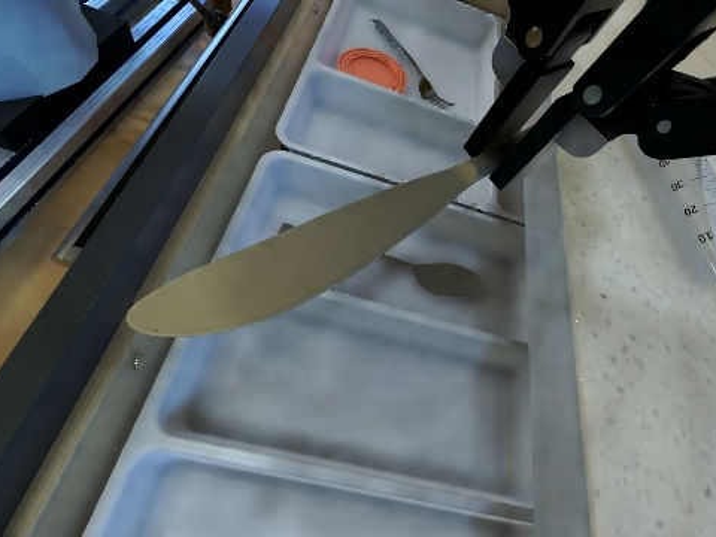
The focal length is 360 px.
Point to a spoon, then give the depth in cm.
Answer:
(464,284), 34.7 cm

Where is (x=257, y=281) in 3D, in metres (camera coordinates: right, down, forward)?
(-0.025, 0.003, 0.090)

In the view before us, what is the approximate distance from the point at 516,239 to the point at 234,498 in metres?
0.32

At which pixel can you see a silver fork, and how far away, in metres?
(425, 96), 0.470 metres

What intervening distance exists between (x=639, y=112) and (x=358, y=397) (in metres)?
0.26

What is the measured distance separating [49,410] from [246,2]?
36.1cm

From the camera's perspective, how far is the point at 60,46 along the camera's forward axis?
0.986 ft

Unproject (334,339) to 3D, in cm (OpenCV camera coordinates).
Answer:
(-1.9, 6.1, 30.5)

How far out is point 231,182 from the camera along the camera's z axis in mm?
272

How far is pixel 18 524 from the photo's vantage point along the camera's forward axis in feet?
0.50

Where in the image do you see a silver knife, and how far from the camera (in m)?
(275, 285), 0.090 m

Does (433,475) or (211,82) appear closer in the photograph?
(211,82)

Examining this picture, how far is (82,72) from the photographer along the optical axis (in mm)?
323

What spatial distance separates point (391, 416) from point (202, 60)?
0.33 m

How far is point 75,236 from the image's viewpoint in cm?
21.0

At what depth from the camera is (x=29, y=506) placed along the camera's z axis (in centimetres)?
15.5

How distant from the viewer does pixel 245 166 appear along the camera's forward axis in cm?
29.3

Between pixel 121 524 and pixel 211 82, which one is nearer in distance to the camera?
pixel 121 524

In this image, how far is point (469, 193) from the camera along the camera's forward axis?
15.89 inches
